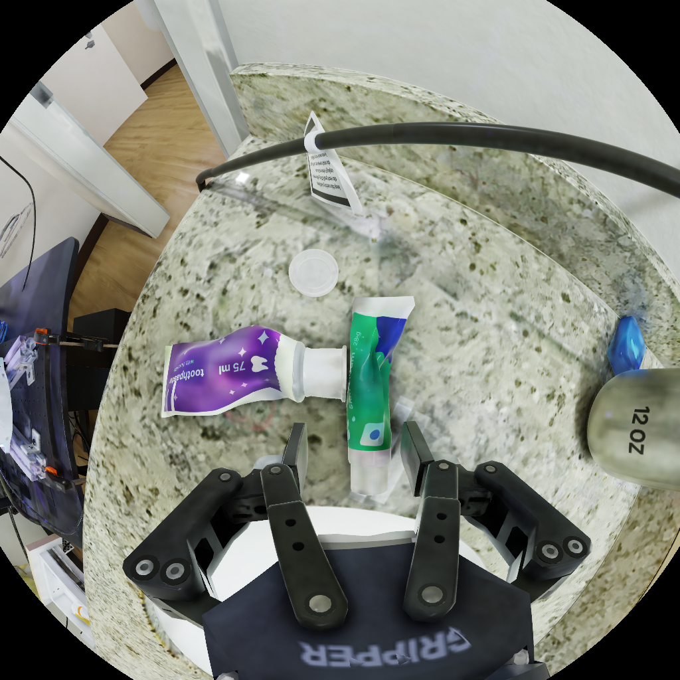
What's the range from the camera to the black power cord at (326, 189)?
15 cm
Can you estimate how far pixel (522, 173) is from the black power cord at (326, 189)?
13 cm
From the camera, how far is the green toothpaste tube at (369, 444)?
14 cm
